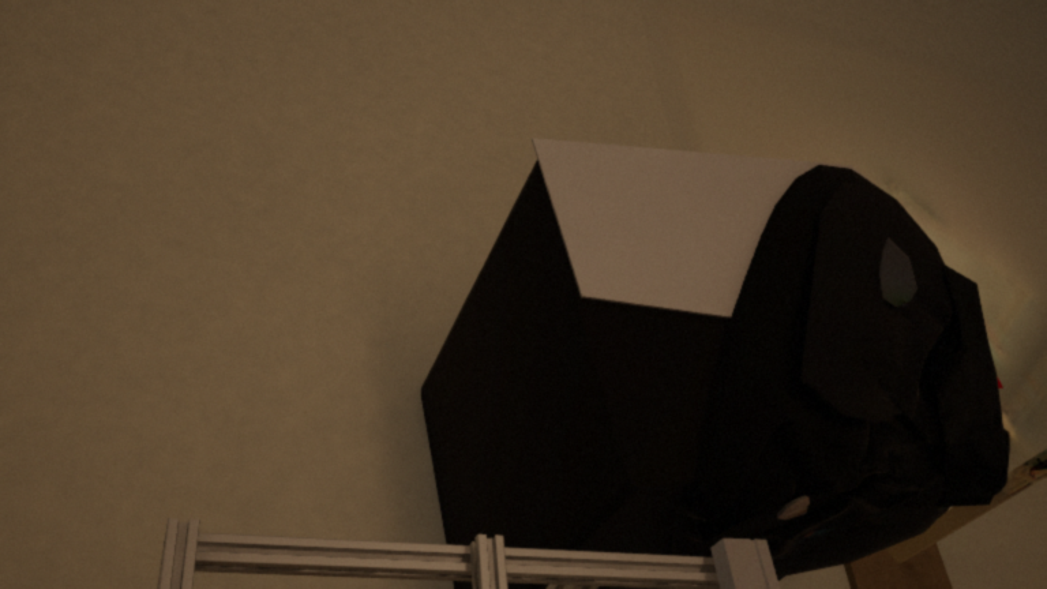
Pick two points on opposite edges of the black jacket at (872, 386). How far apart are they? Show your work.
Physical size ~ 42.0 cm
Edge pixels: (819, 568), (919, 226)
Size in pixels = sqrt((919 - 819)**2 + (568 - 226)**2) = 356 px
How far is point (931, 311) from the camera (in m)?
1.049
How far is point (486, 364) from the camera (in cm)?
116.1
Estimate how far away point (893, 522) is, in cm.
104.1
